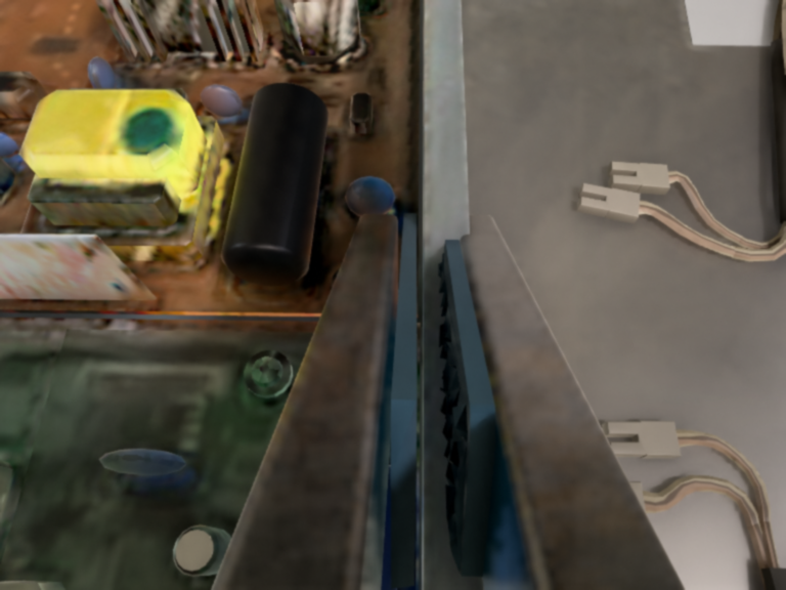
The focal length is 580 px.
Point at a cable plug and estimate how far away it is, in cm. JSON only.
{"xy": [609, 203], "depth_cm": 13.0}
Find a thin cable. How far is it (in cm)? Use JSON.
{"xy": [657, 503], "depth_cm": 10.5}
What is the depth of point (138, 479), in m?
0.10
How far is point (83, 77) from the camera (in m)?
0.13
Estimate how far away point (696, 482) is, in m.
0.11
